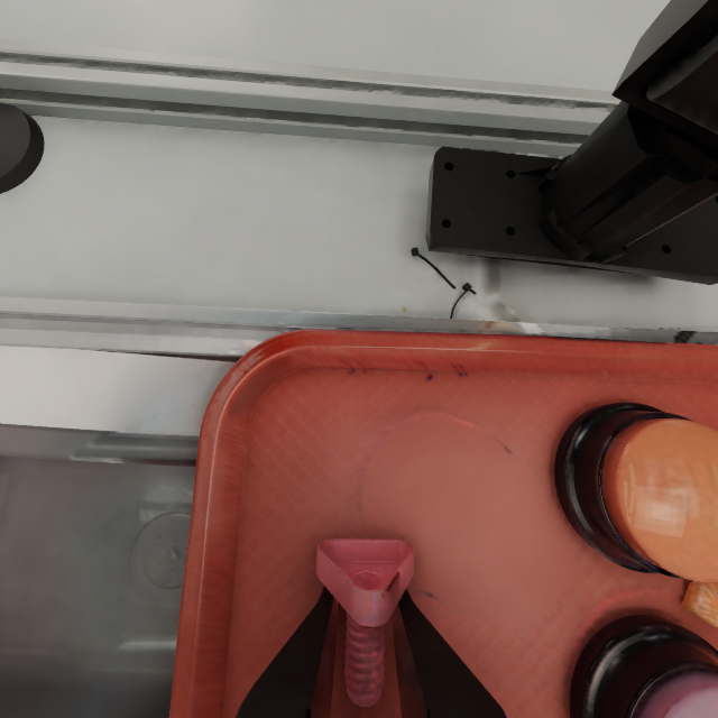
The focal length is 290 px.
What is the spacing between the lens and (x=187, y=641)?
5.13 inches

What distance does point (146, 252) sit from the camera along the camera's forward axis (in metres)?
0.21

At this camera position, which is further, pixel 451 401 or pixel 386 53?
pixel 386 53

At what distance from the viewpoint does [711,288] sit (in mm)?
227

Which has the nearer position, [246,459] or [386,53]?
[246,459]

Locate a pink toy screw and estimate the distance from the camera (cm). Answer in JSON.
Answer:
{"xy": [379, 563], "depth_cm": 15.0}

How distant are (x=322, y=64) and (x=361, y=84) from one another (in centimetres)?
6.6

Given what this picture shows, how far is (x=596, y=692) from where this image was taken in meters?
0.14

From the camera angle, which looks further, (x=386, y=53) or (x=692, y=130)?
(x=386, y=53)

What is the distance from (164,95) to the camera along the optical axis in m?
0.20

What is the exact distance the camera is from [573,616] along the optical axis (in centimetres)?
15.4

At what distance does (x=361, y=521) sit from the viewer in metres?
0.16

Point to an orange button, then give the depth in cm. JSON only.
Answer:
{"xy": [669, 489], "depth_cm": 12.8}

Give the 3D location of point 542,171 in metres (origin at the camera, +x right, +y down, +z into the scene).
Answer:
(0.116, -0.119, 0.182)

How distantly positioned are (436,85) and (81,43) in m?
0.29

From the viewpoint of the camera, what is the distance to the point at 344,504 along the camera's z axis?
0.515ft

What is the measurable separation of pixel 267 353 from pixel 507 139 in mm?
250

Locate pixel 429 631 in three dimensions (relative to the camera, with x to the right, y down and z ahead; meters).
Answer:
(0.026, 0.103, 0.109)

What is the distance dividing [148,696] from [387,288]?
30.1 cm
